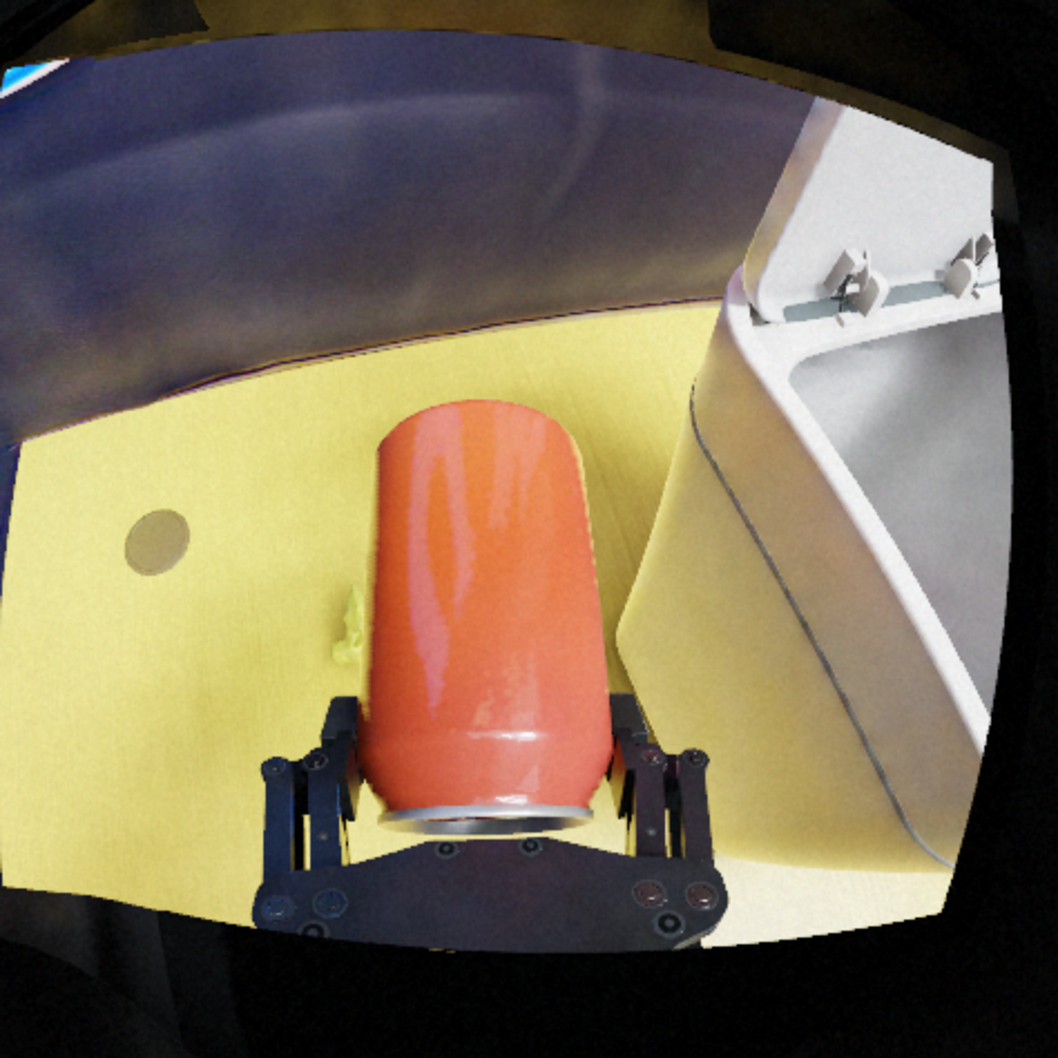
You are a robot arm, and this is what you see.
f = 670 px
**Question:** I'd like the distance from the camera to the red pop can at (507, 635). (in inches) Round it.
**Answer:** 6

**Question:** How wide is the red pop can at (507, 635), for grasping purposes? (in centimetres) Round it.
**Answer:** 6

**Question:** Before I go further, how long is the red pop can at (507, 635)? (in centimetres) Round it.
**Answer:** 12

